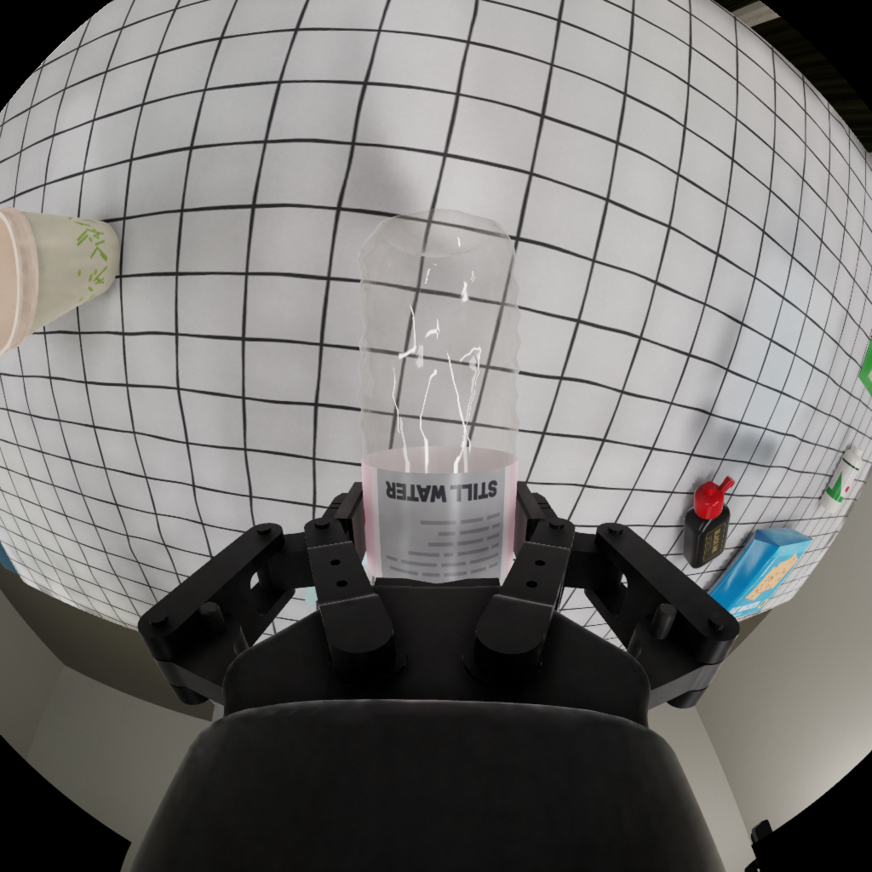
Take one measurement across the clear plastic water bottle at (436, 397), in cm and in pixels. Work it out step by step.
True size ≈ 5.5 cm
Edge pixels: (357, 397), (518, 397)
Size in the image = 518 − 357 = 161 px
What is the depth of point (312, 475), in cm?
23.8
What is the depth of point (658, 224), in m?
0.174
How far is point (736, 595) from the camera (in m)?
0.323
